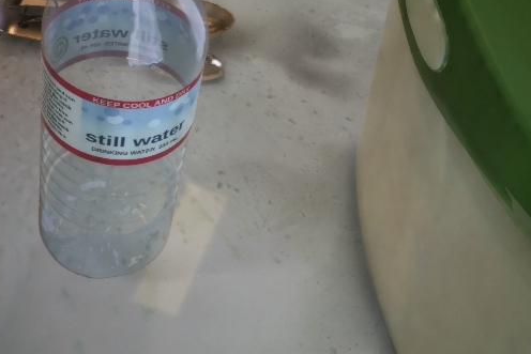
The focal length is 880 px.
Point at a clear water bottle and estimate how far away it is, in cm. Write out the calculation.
Pixel: (134, 19)
Edge pixels: (40, 95), (192, 123)
Size in pixels = √((192 − 40)² + (123 − 95)²) = 155 px
Physical size ≈ 6.2 cm
Distance = focal length × physical size ÷ size in pixels = 880 × 6.2 ÷ 155 = 35.2 cm
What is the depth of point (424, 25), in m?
0.32
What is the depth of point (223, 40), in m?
0.57
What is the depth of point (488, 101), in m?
0.29
